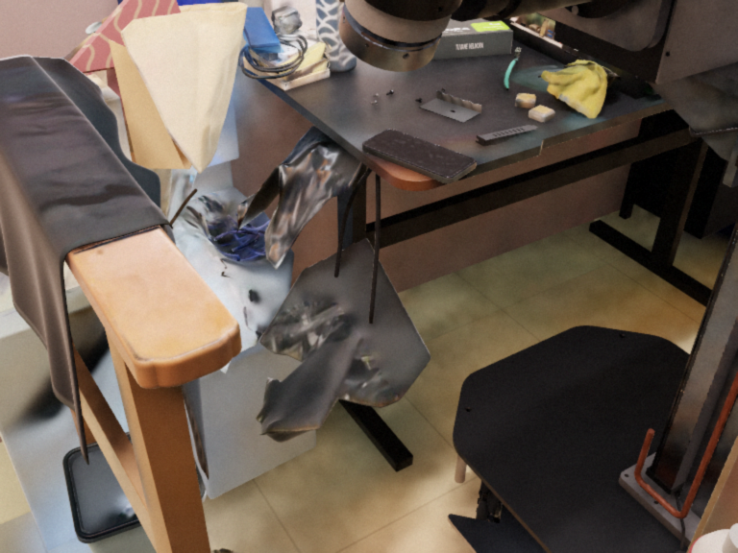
(1) Find which of the black jacket @ [64, 209] and the shiny dark plastic bag @ [310, 174] lies farther from the camera. Format: JSON
Solution: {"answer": "shiny dark plastic bag"}
(2) What distance is the spot at [676, 469] from the camera at, in meters? Format: JSON
Solution: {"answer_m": 1.13}
(3) I want to know how far the crumpled yellow fabric @ [586, 90] is from the camera. Answer in meters. Format: JSON
Solution: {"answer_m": 1.29}
(4) Distance of the phone @ [382, 144] from the lens, in meters? Format: JSON
Solution: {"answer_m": 1.18}
